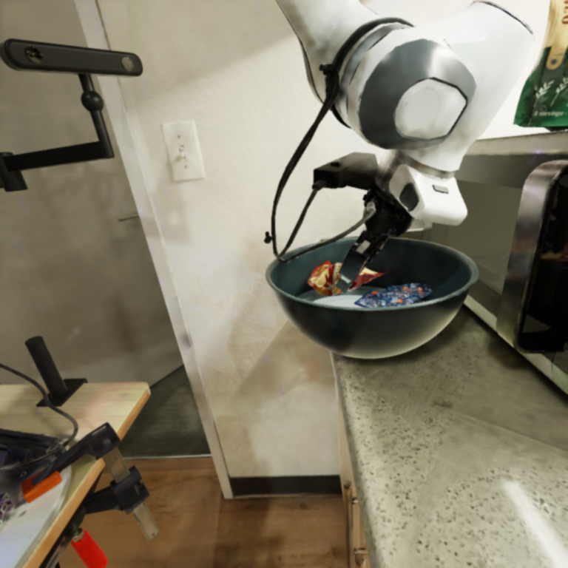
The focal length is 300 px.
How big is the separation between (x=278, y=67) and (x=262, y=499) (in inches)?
52.31

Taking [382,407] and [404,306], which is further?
[382,407]

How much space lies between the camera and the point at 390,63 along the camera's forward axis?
244 millimetres

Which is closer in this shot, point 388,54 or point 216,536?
point 388,54

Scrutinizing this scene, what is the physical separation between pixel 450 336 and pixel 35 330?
4.995 feet

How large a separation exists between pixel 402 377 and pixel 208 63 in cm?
65.3

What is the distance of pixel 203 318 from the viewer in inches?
31.79

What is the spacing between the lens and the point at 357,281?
1.546 ft

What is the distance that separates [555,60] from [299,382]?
0.818m

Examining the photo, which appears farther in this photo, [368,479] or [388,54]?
[368,479]

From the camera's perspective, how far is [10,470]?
0.352 metres

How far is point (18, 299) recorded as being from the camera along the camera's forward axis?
3.879 ft

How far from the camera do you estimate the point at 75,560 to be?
3.226 feet

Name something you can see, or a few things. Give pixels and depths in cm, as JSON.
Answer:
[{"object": "red sachet", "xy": [324, 272], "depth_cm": 52.3}]

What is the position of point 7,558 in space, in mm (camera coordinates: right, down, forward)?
(-256, 255, 275)

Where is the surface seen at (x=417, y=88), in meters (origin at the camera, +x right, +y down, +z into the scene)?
(0.112, -0.164, 0.248)

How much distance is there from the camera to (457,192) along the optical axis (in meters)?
0.345

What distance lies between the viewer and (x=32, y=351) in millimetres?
444
